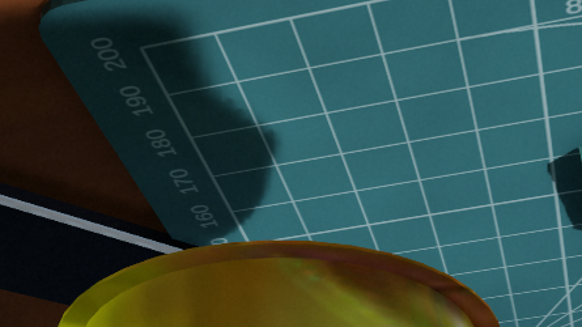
[request] Guess how far point column 374, row 168 is from the lens. No need to be exact.
[reply] I'd estimate 17 cm.
[request] Checking: how far is point column 436, row 100 from point column 407, row 211? No need to be exact.
[reply] It comes to 3 cm.
[request] Report the depth value at point column 319, row 268. No need to be exact.
[reply] I'd estimate 11 cm.
[request] How far does the camera sit from point column 309, row 308? No need to be exact.
[reply] It's about 10 cm away.
